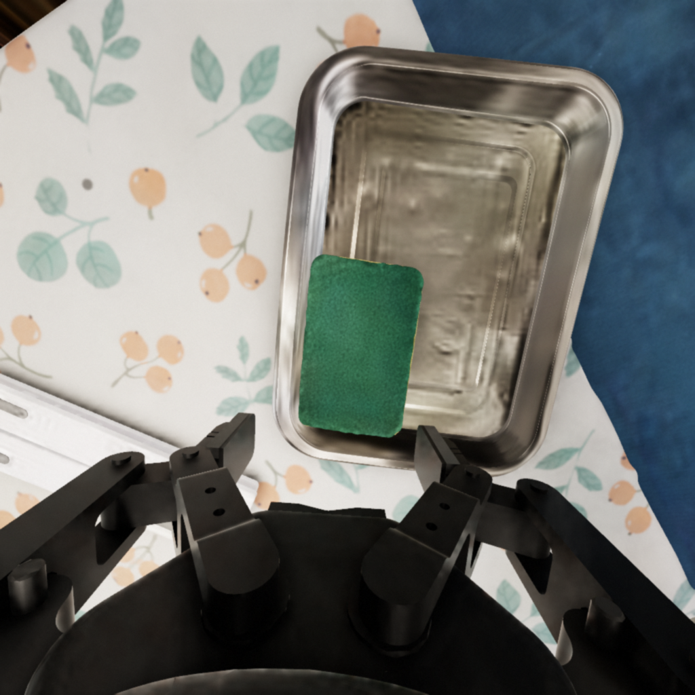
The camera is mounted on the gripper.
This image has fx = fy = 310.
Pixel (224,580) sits 5.0 centimeters from the camera.
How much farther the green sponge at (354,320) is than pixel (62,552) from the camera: 11.7 centimeters.
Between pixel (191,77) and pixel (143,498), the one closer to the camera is pixel (143,498).
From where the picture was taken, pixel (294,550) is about 6.7 centimeters away.
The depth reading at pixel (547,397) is 20.0 centimeters.
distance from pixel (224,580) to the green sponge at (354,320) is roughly 14.8 centimeters
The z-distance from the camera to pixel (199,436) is 23.3 centimeters.
